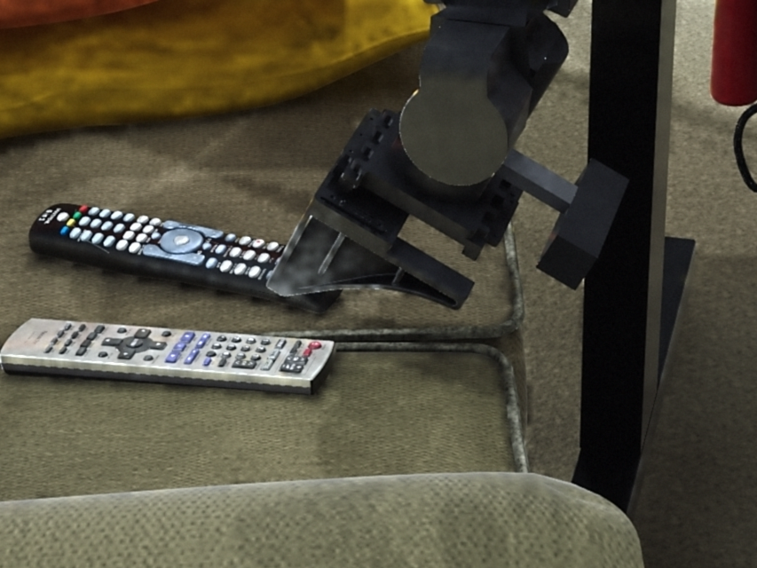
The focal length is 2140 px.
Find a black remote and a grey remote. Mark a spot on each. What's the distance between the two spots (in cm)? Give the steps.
Black remote: at (199, 259), depth ~ 129.8 cm
Grey remote: at (43, 348), depth ~ 123.7 cm
Gap across the image ~ 10.1 cm
Depth gap = 129.8 - 123.7 = 6.1 cm
Straight-line distance = sqrt(gap across the image**2 + depth gap**2) = sqrt(10.1**2 + 6.1**2) = 11.8 cm
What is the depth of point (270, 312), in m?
1.284
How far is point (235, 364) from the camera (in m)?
1.205
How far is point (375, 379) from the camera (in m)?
1.213
